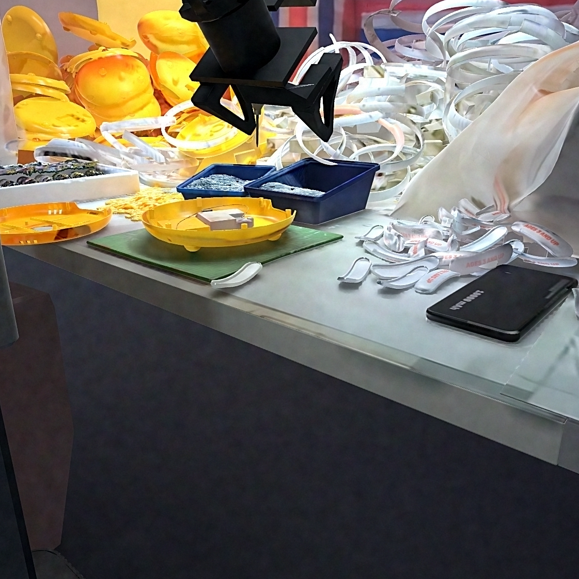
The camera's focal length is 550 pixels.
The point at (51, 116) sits 1.27 m from the camera.
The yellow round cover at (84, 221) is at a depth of 0.78 m.
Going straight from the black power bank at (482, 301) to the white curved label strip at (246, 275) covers 0.22 m.
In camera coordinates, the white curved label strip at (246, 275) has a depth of 0.55 m.
